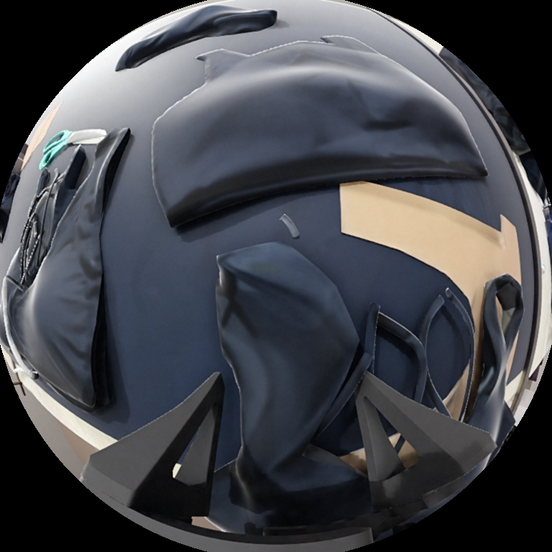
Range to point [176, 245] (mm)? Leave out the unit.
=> 109
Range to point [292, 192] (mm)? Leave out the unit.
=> 110
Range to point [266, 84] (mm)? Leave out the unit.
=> 85
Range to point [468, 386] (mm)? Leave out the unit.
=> 82
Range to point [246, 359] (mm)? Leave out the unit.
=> 85
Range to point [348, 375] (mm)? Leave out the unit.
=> 105
